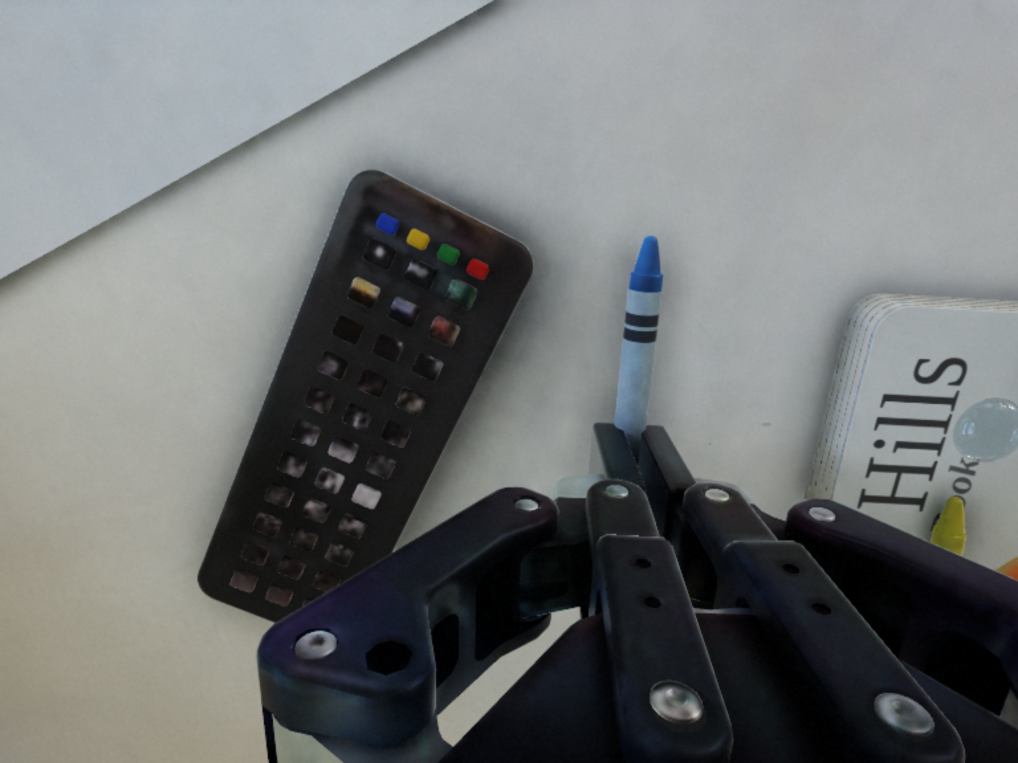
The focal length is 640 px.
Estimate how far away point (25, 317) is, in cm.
18.2
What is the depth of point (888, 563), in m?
0.109
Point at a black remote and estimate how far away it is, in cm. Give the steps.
Location: (358, 390)
Edge pixels: (274, 373), (441, 456)
Size in the image = sqrt((441 - 274)^2 + (456 - 373)^2) = 186 px
Actual size ≈ 4.9 cm
Distance from the camera = focal length * actual size / size in the image = 640 * 4.9 / 186 = 16.9 cm
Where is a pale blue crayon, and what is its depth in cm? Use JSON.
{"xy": [640, 366], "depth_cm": 15.5}
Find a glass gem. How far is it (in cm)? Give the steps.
Location: (974, 440)
Edge pixels: (990, 399), (990, 462)
Size in the image = 462 - 399 = 63 px
Actual size ≈ 1.7 cm
Distance from the camera = focal length * actual size / size in the image = 640 * 1.7 / 63 = 17.3 cm
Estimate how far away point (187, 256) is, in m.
0.176
